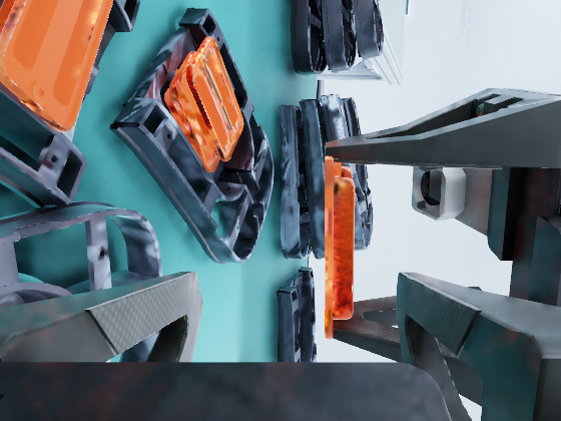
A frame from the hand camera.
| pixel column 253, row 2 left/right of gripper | left |
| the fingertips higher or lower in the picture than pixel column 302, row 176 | lower |
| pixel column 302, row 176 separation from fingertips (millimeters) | 326 |
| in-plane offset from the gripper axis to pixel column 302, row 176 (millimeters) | left by 10, then down by 56 |
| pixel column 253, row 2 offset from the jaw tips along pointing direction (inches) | 11.1 |
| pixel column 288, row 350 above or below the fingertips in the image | below |
